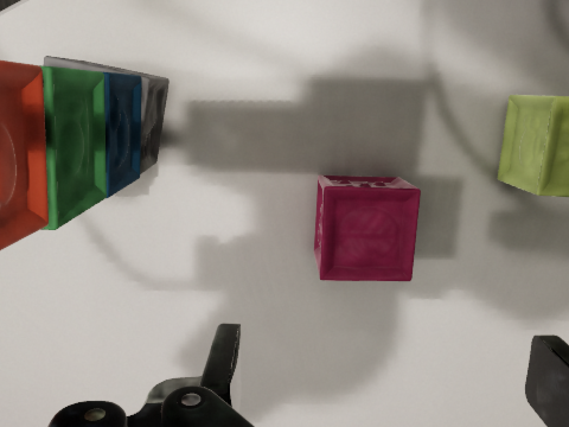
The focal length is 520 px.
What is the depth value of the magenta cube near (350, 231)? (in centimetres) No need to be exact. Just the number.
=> 30
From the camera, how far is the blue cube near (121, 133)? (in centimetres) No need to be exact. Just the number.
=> 25
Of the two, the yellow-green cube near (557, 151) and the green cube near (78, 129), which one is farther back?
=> yellow-green cube
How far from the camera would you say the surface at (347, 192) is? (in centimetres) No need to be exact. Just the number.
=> 29
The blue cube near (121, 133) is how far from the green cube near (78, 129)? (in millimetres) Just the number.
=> 51
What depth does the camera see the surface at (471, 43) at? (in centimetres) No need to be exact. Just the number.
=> 32
